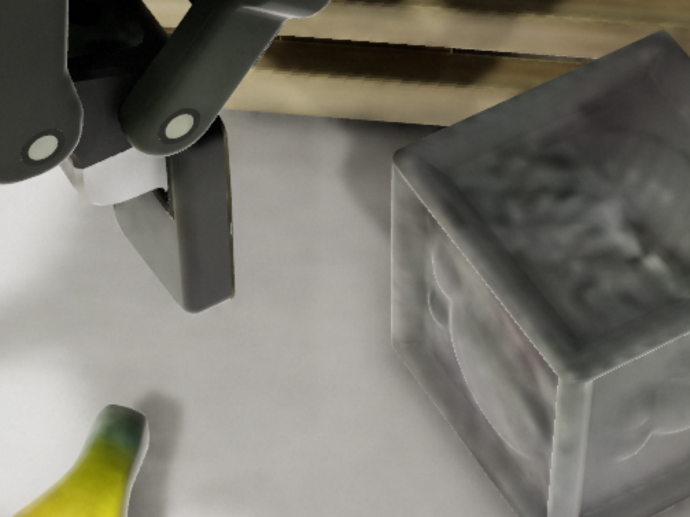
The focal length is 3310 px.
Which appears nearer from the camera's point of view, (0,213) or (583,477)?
(583,477)

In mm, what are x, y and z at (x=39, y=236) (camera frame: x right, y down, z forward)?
(-55, -4, 596)

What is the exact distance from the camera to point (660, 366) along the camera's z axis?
527mm

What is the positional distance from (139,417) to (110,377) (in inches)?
1.27

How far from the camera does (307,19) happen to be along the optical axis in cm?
59.0

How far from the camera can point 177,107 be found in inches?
15.77

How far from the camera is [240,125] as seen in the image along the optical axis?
0.612 metres

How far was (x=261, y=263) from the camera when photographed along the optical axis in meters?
0.592

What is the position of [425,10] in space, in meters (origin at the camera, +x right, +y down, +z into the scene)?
(0.014, -0.044, 0.585)

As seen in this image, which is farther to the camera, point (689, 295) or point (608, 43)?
point (608, 43)

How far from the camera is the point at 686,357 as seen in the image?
52.9cm

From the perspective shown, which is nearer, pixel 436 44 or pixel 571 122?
pixel 571 122

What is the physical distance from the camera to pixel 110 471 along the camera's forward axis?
53.4 cm

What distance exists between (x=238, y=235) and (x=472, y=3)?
0.195ft

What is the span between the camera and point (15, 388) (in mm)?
575

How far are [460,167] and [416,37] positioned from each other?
0.058 m

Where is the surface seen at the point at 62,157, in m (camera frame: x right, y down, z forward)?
(-0.034, -0.012, 0.396)

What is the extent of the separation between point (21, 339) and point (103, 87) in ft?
0.616

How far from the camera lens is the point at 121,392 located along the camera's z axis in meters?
0.574

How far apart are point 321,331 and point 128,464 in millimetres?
59

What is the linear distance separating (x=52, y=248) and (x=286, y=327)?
46 millimetres
